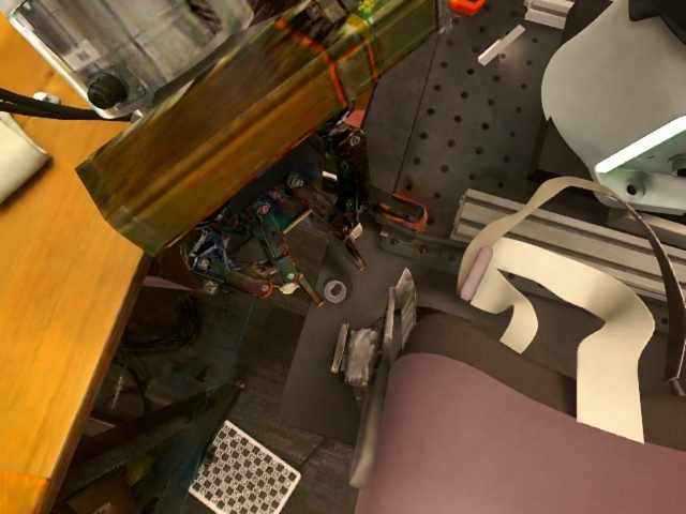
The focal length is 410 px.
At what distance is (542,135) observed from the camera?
1.066ft

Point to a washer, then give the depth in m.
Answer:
[333, 298], 0.343 m

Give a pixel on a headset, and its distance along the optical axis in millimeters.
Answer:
(546, 441), 147 millimeters

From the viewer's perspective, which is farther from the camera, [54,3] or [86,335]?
[86,335]

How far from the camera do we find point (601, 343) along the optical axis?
0.184 metres

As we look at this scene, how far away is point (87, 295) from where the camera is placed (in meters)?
0.324

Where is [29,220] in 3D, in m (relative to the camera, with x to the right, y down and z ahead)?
(-0.260, -0.031, 0.337)

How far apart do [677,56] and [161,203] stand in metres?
0.283

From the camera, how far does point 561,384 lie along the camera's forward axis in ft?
0.570

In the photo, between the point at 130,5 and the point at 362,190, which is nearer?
the point at 130,5

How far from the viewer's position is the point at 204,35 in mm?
159

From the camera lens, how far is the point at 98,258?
0.330 meters

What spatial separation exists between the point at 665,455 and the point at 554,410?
0.138ft

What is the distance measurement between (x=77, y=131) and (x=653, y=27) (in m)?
0.428

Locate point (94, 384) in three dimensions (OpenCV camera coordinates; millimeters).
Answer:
(-194, 100, 317)

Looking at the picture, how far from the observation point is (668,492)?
14.2cm

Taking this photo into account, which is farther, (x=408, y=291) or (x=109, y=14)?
(x=408, y=291)

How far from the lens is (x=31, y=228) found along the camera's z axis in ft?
1.101

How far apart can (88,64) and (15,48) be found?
0.320 meters
